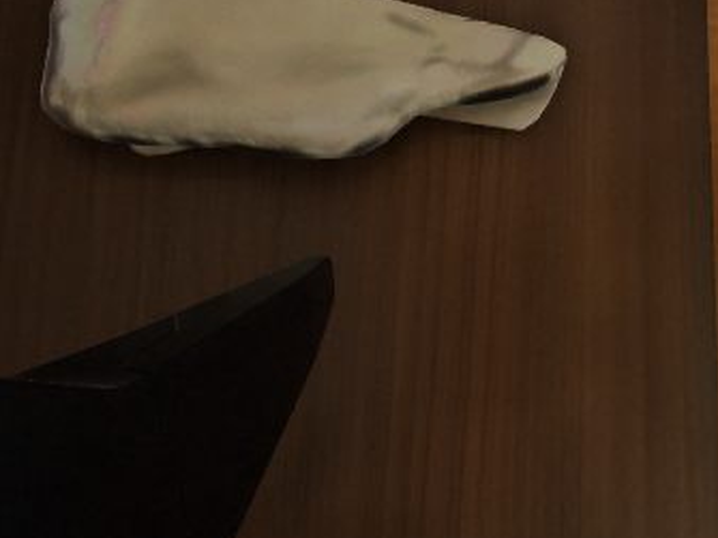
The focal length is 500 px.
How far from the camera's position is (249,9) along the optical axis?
19.4cm

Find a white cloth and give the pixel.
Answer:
(140, 50)

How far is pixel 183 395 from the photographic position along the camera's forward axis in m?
0.072

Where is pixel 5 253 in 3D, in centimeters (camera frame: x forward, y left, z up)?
(24.7, 13.2, 1.2)

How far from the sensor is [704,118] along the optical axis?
172mm

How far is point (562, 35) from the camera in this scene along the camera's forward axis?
185 millimetres

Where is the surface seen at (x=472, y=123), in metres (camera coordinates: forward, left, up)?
(0.192, -0.051, 0.062)

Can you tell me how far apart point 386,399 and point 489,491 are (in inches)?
2.12

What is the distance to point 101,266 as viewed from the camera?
0.238 metres

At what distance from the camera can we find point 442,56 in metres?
0.177

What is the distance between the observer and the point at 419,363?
0.208 metres

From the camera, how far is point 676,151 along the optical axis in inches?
6.94

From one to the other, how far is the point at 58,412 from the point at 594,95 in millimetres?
199
